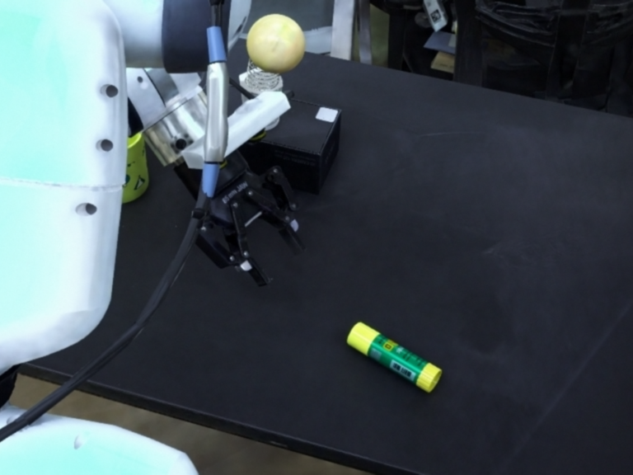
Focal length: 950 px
Measured from the camera, the closer of the black box at (292, 128) and the spot at (91, 60) is the spot at (91, 60).
Looking through the camera, the spot at (574, 119) is about 4.8 feet away.
From the look of it, the toy at (274, 49) is 3.8 feet from the camera.
The camera depth at the spot at (200, 165) is 3.3 feet.
The spot at (478, 118) sits 4.7 feet from the camera.
Measured from the camera, the farther of the spot at (195, 7) and the spot at (338, 277) is the spot at (338, 277).
